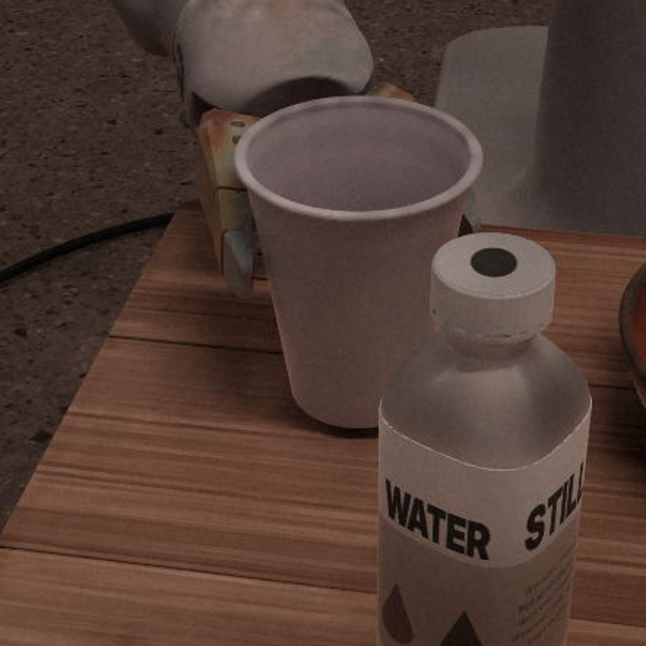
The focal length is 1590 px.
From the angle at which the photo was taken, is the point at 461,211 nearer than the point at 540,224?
Yes

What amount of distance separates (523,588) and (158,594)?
204mm

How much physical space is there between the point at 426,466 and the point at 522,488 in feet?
0.094

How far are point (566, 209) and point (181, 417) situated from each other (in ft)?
1.562

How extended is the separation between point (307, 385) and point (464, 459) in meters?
0.259

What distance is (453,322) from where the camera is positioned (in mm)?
443

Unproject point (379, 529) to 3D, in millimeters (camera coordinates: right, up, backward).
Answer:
(18, -65, -496)

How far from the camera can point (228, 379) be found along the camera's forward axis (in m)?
0.757

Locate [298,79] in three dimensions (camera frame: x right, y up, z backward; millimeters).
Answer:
(-11, 112, -733)

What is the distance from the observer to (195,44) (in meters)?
0.747

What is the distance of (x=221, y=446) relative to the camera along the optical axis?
0.714 metres

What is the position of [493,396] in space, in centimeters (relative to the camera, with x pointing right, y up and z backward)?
(4.8, -2.1, -44.8)

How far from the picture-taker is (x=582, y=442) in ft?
1.548

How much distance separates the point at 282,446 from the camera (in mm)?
714

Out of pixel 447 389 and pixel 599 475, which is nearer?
pixel 447 389

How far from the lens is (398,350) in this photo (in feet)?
2.242

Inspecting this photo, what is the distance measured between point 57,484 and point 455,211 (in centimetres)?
21.0

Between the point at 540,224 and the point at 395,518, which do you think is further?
the point at 540,224

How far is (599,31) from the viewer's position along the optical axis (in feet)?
3.441

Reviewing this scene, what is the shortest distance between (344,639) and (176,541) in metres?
0.090

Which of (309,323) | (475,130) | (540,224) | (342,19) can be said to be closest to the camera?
(309,323)

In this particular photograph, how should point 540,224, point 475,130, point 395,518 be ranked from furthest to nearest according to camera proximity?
point 475,130 → point 540,224 → point 395,518

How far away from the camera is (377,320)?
0.667m
